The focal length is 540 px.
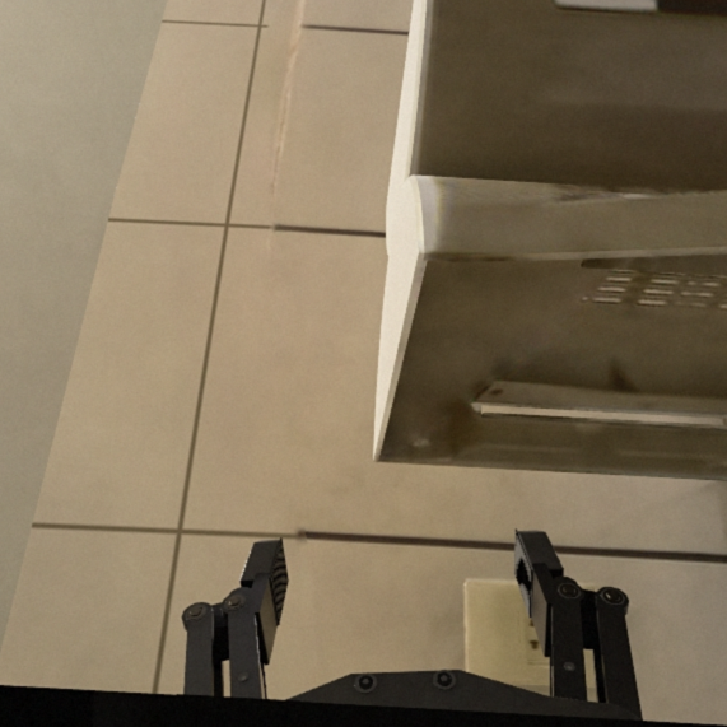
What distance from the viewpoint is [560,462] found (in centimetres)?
28.1

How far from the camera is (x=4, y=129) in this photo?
0.632 meters

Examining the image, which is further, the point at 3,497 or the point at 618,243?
the point at 3,497

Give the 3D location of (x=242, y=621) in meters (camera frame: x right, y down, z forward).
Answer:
(-0.030, 0.065, 0.138)

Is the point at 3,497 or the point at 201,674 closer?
the point at 201,674

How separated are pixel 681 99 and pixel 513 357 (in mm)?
133

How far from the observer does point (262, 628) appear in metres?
0.143

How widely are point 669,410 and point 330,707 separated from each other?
315 millimetres

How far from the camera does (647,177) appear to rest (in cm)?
20.4

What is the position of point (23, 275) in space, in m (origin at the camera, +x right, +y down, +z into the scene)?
(-0.354, -0.092, 0.565)

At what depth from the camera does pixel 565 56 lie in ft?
0.596

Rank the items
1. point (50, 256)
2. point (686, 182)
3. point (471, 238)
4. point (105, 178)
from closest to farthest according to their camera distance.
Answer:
point (471, 238) < point (686, 182) < point (50, 256) < point (105, 178)

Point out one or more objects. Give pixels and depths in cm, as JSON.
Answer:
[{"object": "beige cover", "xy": [615, 279], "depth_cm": 25.2}]

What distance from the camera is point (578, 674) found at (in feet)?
0.391

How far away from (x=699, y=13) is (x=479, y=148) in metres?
0.082

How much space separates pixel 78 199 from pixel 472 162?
0.547 metres

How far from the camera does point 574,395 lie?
286 millimetres

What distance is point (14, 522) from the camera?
483 mm
